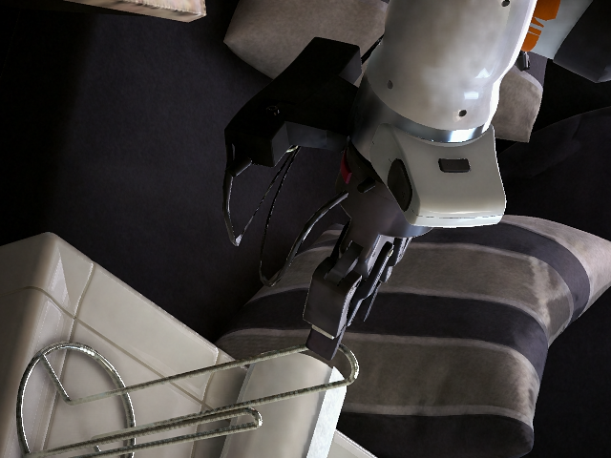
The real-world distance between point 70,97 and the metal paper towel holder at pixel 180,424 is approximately 1.04 metres.
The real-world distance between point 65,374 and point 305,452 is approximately 0.22 metres.
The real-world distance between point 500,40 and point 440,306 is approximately 1.20 metres.
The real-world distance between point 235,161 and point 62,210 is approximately 1.12 metres.
